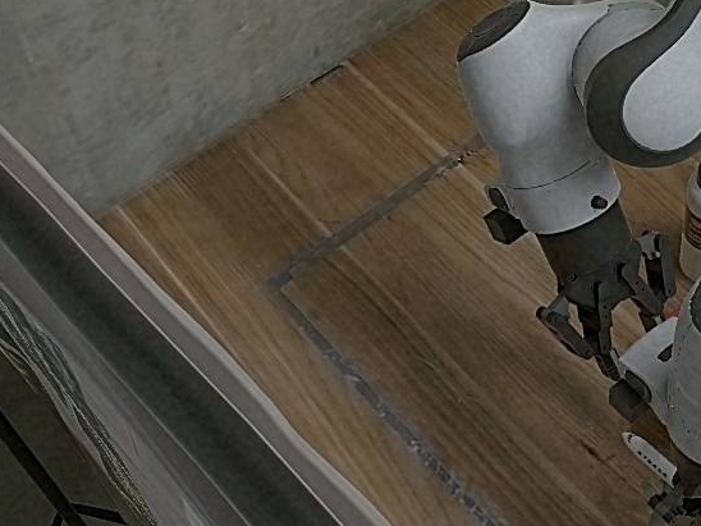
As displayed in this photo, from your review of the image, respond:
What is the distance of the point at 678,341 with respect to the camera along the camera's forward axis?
3.006ft

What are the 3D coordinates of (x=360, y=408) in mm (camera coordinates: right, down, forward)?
(10, 153, 1361)

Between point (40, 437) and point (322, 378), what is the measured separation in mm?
573

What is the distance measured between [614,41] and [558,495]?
0.50 meters

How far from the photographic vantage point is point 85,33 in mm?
1384

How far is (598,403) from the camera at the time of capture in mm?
1327

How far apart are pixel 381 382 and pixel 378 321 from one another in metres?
0.08

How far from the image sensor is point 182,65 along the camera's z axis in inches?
58.90

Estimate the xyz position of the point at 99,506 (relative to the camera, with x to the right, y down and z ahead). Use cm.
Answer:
(-38.6, 37.3, 197.1)

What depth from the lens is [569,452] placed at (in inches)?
51.20

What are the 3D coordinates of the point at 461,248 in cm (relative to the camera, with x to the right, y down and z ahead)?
(12.4, -1.6, 146.0)

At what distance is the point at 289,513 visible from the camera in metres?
0.32

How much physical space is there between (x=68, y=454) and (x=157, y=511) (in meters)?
1.11

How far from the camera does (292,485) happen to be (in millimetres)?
323

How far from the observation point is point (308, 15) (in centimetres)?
156.4

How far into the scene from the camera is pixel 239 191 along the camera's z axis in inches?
61.18
